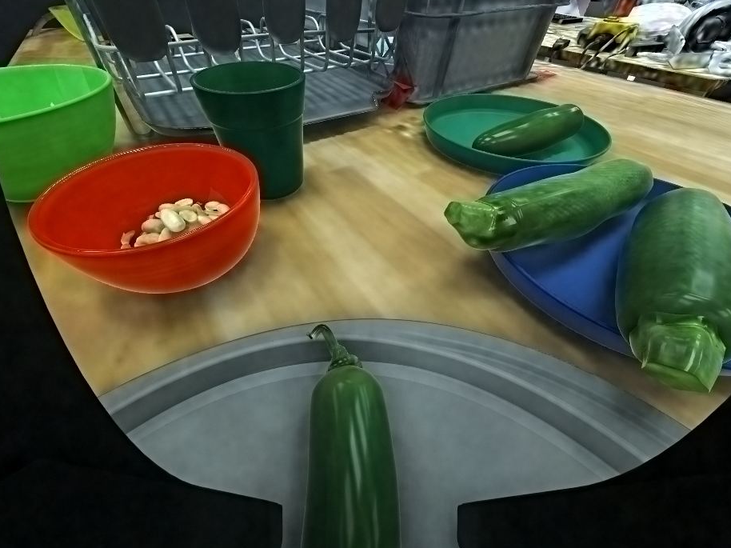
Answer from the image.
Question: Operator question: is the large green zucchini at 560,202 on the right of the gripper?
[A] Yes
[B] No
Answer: A

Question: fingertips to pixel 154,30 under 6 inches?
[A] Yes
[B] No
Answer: B

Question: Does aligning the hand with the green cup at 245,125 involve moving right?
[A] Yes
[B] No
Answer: B

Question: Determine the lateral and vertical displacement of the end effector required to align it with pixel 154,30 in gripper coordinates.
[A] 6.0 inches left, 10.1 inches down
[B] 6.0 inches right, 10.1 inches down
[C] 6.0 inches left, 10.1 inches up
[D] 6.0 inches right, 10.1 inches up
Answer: C

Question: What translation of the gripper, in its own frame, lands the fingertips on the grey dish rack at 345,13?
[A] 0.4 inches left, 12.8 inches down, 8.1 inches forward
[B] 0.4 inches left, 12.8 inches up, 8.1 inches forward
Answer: B

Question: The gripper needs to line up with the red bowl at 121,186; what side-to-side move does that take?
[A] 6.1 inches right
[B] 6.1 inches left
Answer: B

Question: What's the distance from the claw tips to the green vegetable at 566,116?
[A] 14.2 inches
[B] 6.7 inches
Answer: A

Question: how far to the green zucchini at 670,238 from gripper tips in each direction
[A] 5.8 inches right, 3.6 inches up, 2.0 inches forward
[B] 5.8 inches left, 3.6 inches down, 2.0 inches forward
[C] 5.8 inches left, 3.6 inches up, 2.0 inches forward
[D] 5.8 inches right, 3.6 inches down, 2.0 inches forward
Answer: A

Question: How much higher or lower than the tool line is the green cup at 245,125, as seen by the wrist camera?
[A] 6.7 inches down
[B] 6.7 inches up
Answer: B

